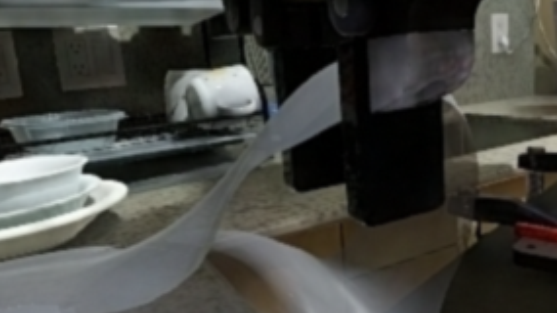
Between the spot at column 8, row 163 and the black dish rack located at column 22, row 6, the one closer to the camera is the spot at column 8, row 163.
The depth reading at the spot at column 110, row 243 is 50.2 centimeters.
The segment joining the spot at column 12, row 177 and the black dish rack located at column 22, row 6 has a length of 27.1 centimeters.
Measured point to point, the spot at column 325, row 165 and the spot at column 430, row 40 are 5.5 centimeters apart.
